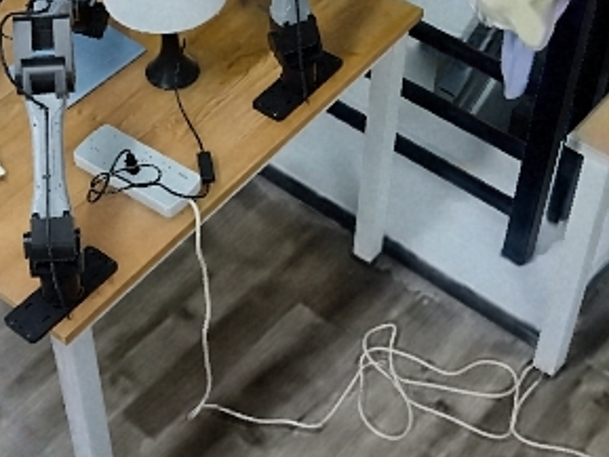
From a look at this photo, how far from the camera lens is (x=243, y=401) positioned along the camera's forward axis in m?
2.853

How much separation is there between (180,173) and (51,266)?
0.331 meters

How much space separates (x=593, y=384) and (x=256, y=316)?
2.510 ft

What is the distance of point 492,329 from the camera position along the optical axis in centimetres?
299.5

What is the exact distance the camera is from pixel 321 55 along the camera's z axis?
234.3 centimetres

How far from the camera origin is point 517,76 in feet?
8.409

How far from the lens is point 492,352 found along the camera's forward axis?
295.4 centimetres

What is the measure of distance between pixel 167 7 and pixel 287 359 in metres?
1.033

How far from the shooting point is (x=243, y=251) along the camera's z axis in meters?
3.124

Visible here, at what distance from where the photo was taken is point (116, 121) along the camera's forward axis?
233.3cm

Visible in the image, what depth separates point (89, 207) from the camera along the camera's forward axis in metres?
2.198

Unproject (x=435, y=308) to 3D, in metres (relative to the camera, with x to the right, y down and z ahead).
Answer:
(0.301, 0.185, 3.029)

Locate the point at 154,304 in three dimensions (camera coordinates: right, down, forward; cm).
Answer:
(-35.1, 17.7, 301.6)

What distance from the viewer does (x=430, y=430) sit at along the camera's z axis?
9.250 ft

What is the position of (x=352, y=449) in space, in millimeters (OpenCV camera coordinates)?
(101, 470, 2784)
